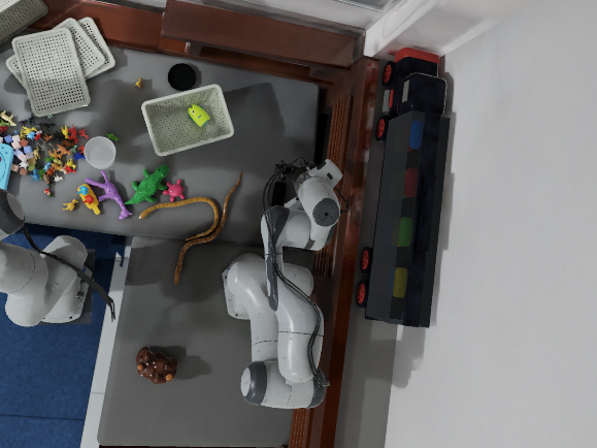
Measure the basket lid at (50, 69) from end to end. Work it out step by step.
True size ≈ 26.2 cm
Edge pixels: (39, 32), (63, 111)
Size in pixels = √((63 - 39)² + (111 - 32)²) = 83 px
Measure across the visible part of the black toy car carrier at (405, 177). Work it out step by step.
True size ≈ 81.2 cm
Edge pixels: (391, 324), (418, 49)
Size in pixels = √((418 - 391)² + (324 - 49)²) = 276 px
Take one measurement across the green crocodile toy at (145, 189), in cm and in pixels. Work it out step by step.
True size ≈ 16.3 cm
Edge pixels: (134, 203), (167, 166)
Size in pixels = √((167 - 134)² + (203 - 166)²) = 50 px
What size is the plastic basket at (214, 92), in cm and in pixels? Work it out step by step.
True size ≈ 26.2 cm
Edge pixels: (148, 130), (226, 108)
Size in pixels = √((226 - 148)² + (130 - 108)²) = 81 px
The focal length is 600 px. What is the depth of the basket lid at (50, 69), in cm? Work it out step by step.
Distance from the camera = focal length × true size / size in pixels = 600 × 26.2 / 83 = 189.4 cm
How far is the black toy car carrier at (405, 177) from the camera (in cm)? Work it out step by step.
Distance from the camera = focal length × true size / size in pixels = 600 × 81.2 / 276 = 176.5 cm
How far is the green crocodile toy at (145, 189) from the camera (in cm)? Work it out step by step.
Distance from the camera = focal length × true size / size in pixels = 600 × 16.3 / 50 = 195.6 cm
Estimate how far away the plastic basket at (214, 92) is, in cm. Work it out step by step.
Distance from the camera = focal length × true size / size in pixels = 600 × 26.2 / 81 = 194.1 cm
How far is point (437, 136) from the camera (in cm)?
168.9
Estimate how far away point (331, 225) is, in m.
1.481
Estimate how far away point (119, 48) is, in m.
2.048
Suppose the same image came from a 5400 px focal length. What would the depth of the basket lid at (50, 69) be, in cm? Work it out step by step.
Distance from the camera = focal length × true size / size in pixels = 5400 × 26.2 / 83 = 1704.6 cm
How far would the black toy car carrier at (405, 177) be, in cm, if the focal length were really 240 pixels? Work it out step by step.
Distance from the camera = focal length × true size / size in pixels = 240 × 81.2 / 276 = 70.6 cm
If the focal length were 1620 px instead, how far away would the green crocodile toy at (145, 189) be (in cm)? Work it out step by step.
Distance from the camera = focal length × true size / size in pixels = 1620 × 16.3 / 50 = 528.1 cm
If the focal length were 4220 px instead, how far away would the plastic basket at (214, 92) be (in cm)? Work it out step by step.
Distance from the camera = focal length × true size / size in pixels = 4220 × 26.2 / 81 = 1365.0 cm
